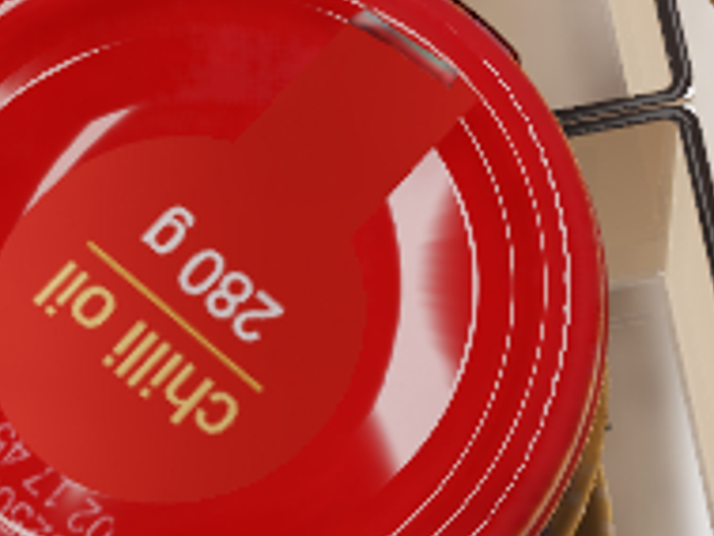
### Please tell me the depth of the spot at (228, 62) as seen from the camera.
About 164mm from the camera.

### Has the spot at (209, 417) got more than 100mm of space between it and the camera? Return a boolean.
true

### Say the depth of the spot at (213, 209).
Around 159mm.

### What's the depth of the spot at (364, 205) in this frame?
The camera is 158mm from the spot at (364, 205).

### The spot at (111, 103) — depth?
164mm from the camera.

